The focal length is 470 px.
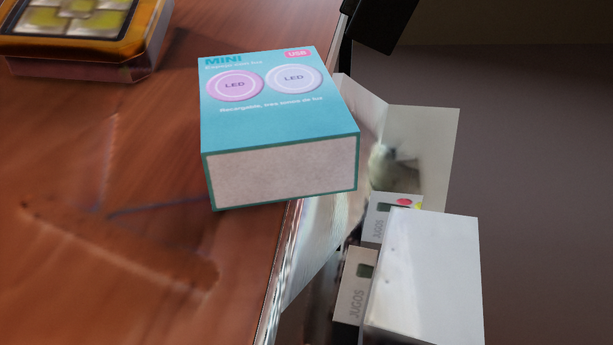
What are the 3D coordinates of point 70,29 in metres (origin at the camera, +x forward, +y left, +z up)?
(0.422, 0.211, 0.129)

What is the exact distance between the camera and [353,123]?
10.89 inches

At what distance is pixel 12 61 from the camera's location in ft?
1.37

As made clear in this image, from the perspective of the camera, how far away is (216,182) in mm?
268

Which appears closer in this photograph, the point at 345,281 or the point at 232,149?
the point at 232,149

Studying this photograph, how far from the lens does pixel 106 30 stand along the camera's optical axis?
0.42 m

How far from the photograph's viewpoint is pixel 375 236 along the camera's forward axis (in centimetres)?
109.2

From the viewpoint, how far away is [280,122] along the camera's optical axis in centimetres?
27.8

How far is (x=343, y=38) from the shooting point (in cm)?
113.9

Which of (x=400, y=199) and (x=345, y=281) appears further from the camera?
(x=400, y=199)

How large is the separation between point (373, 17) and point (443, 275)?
72.6cm

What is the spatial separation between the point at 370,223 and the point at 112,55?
2.750 feet

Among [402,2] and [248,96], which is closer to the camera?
[402,2]

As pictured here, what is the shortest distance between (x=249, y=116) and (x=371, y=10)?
11.2 centimetres

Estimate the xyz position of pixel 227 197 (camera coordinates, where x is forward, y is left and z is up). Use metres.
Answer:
(0.277, 0.046, -0.015)

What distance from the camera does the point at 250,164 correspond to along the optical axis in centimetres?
26.6

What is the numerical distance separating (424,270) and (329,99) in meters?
0.63
